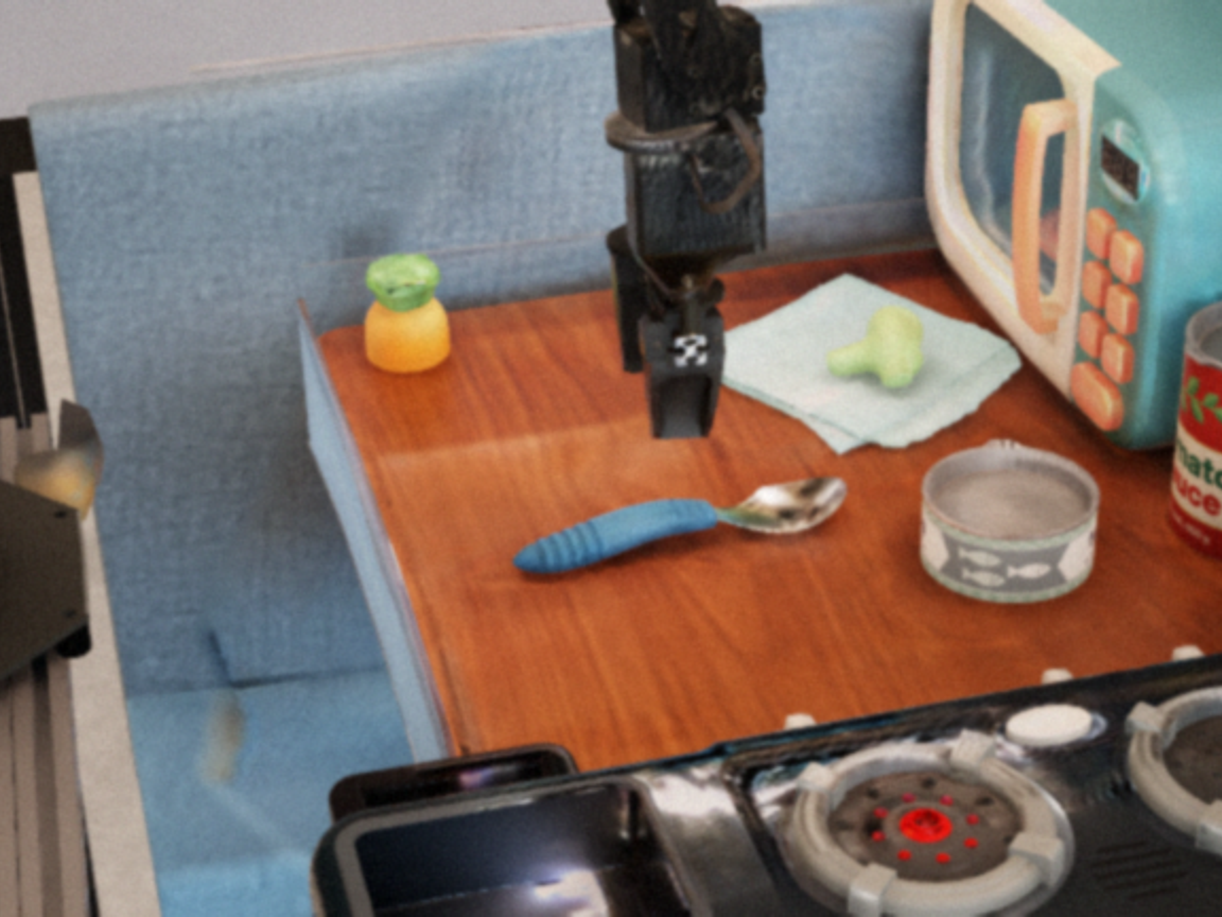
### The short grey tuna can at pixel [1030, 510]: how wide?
Somewhere near 65 mm.

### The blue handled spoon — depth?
The depth is 1040 mm.

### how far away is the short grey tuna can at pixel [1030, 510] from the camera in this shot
Around 1029 mm.

